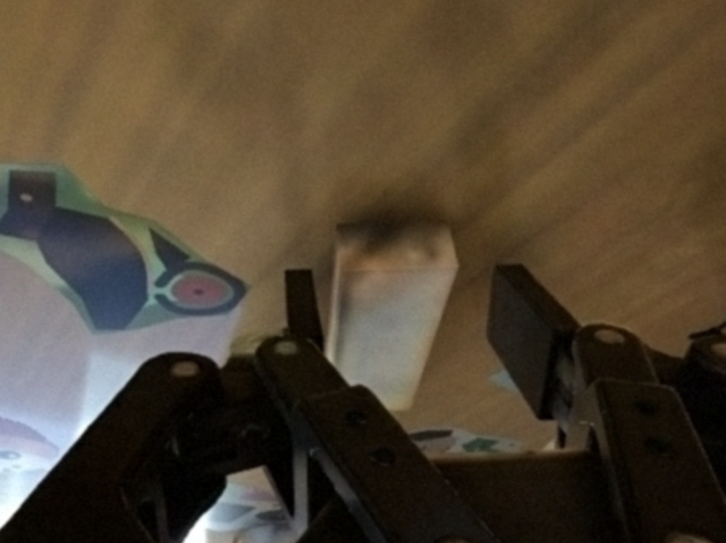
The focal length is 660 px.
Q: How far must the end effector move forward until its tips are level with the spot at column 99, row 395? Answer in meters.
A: 0.04
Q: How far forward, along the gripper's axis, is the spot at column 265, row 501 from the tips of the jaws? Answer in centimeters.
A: 10
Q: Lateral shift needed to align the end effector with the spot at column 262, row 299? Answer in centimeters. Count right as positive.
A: -4
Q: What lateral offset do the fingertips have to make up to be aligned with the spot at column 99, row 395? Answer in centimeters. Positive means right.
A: -9
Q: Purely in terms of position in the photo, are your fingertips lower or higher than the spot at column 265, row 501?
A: higher
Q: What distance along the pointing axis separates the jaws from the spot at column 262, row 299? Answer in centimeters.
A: 1
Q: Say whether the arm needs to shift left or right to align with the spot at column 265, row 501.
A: left
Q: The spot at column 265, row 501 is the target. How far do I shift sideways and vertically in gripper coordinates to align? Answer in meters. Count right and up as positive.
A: [-0.04, -0.16]
